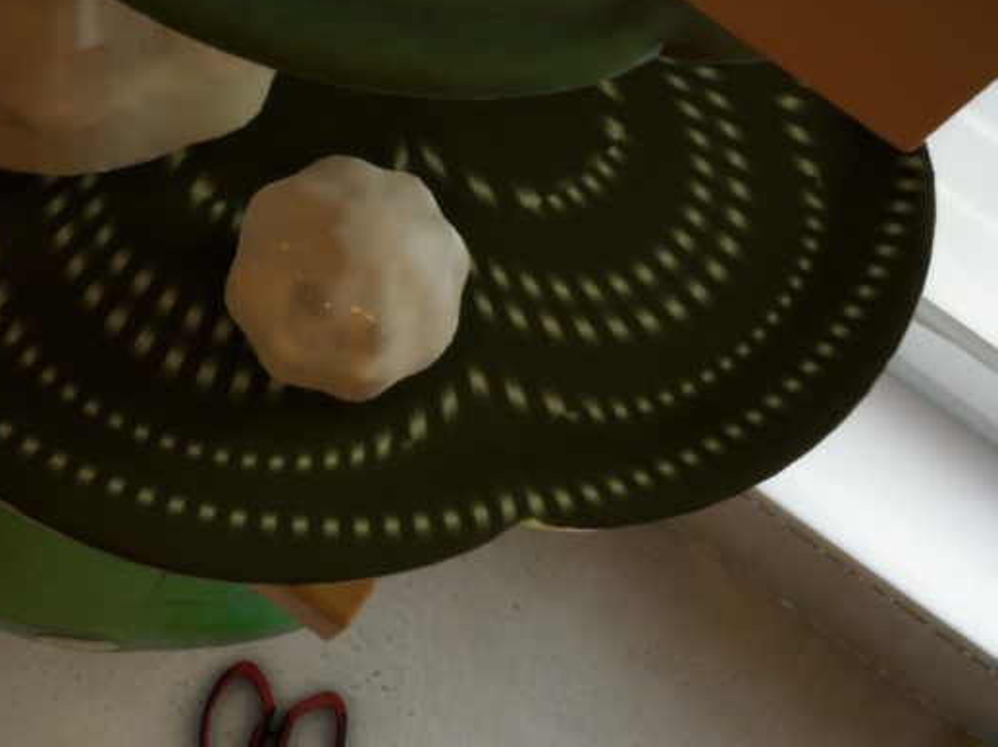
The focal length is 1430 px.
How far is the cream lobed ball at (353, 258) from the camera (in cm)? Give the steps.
Physical span ≈ 4.7 cm
Opposite edges: (317, 390), (379, 167)
Span in the image = sqrt((379 - 317)^2 + (390 - 167)^2) = 231 px
Distance from the camera = focal length * physical span / span in the image = 1430 * 4.7 / 231 = 29.1 cm
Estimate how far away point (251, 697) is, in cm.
91.9
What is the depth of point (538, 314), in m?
0.33
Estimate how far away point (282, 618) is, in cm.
72.3
